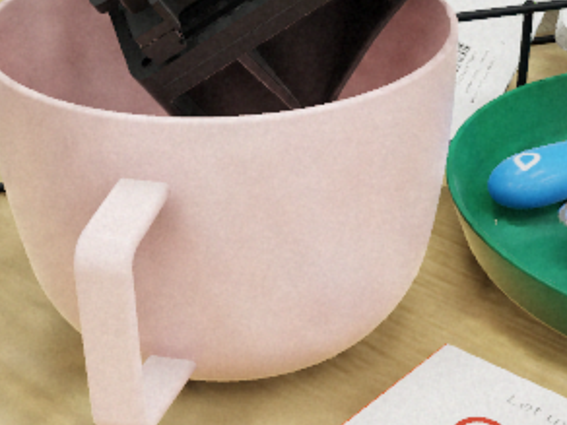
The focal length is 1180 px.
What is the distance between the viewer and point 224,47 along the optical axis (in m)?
0.28

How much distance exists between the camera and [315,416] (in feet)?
1.01

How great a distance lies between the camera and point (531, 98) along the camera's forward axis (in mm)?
433

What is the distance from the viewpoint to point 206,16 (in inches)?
10.94

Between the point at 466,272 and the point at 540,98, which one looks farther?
the point at 540,98

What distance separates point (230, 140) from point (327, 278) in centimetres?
4.9

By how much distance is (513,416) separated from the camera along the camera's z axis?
28.7 cm

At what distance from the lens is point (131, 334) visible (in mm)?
255

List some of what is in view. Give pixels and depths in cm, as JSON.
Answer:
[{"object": "pink cup", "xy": [166, 200], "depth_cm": 27.0}, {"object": "blue fork", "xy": [546, 169], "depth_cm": 38.1}]

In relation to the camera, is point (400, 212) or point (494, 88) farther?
point (494, 88)

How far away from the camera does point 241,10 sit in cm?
27.3

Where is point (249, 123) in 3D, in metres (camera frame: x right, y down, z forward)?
(-0.007, -0.020, 0.260)

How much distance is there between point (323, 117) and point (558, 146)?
0.501 feet

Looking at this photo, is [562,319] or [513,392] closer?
[513,392]

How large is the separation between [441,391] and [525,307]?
55 millimetres

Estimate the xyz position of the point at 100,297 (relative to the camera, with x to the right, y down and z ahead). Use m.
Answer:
(-0.039, 0.018, 0.251)

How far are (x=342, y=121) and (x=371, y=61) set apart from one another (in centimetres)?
10.0

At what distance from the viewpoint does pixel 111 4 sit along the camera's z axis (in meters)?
0.28
